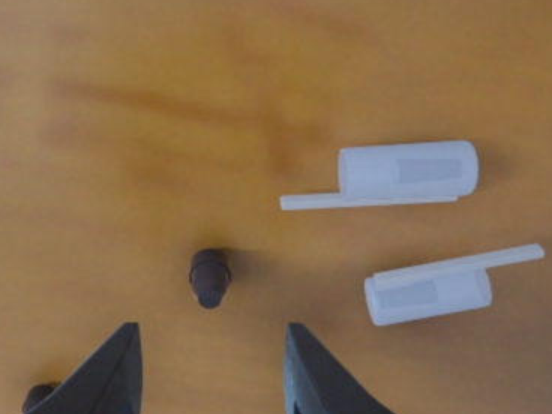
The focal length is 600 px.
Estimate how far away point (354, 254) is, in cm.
13.0
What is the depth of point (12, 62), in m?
0.110
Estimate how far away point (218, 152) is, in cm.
11.9
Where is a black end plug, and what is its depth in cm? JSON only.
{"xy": [210, 273], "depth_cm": 12.1}
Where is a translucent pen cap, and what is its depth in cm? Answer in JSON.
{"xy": [395, 171], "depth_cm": 10.9}
